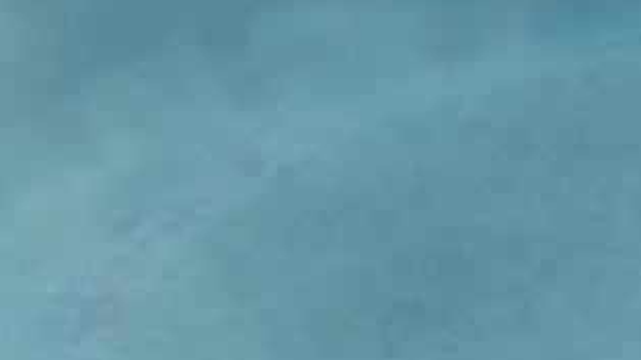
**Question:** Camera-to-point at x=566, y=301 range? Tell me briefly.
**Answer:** 14 inches from the camera.

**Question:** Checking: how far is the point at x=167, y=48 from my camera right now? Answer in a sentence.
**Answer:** The depth is 12 inches.

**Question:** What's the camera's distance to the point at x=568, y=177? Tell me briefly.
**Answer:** Depth: 13 inches.

